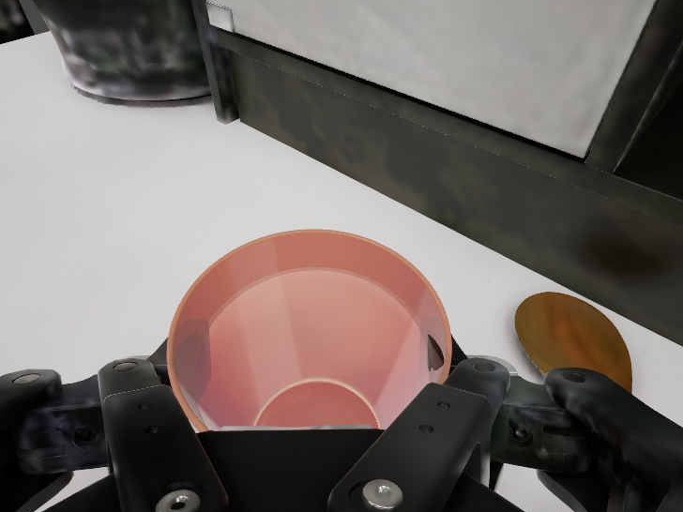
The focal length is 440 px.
> how far point x=592, y=363 from point x=523, y=136
[m] Just the number.
0.115
> Distance of point x=20, y=85 from the lens? [m] Just the number.
0.446
> Check whether the distance from the camera to point x=193, y=175 exceeds 0.2m. Yes or no?
yes
> depth from camera for point x=595, y=397
[m] Just the number.
0.089
> What's the 3D distance point x=20, y=85 to point x=149, y=260? [m] Just the number.
0.323
